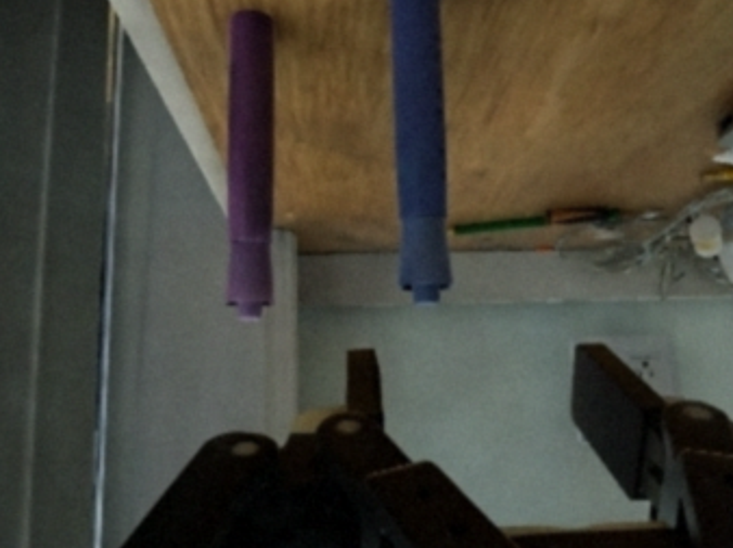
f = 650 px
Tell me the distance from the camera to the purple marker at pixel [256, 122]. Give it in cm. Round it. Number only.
25

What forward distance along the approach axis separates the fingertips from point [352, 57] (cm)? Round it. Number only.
15

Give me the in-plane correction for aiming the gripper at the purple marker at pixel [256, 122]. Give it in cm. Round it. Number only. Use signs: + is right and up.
-6, +6

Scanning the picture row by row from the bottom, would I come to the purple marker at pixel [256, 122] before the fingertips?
no

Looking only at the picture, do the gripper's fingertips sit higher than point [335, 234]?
no

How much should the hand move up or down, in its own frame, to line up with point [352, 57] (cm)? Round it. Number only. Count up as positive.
+9

